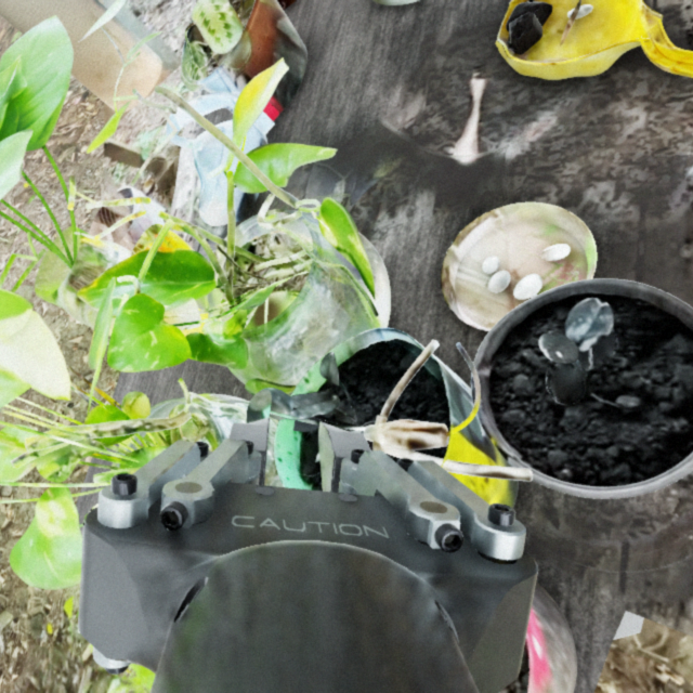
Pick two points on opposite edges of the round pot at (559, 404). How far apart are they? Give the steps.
Actual size ≈ 12.0 cm
Edge pixels: (599, 278), (613, 498)
Size in the image = √((613 - 599)² + (498 - 278)²) = 220 px
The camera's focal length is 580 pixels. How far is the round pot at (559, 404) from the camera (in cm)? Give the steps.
Distance from the camera = focal length · actual size / size in the image = 580 · 12.0 / 220 = 31.6 cm
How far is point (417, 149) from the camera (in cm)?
56.9
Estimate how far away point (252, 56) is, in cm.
66.2
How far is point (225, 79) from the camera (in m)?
0.67
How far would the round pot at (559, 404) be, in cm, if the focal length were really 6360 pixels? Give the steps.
Distance from the camera = focal length · actual size / size in the image = 6360 · 12.0 / 220 = 346.9 cm
